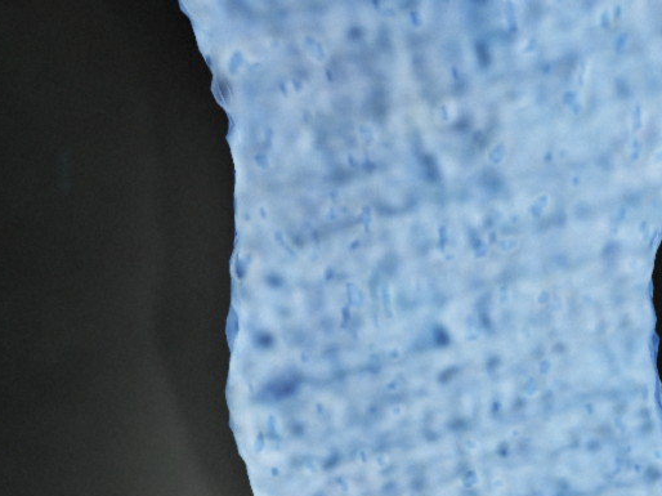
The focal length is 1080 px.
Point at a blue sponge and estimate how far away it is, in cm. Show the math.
Position in the image: (442, 218)
Edges: (229, 309), (652, 302)
Size in the image = √((652 - 229)² + (309 - 302)²) = 423 px
Real size ≈ 5.5 cm
Distance from the camera = focal length · real size / size in the image = 1080 · 5.5 / 423 = 14.0 cm
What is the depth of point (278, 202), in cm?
13.5
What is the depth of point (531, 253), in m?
0.139
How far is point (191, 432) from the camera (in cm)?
16.8
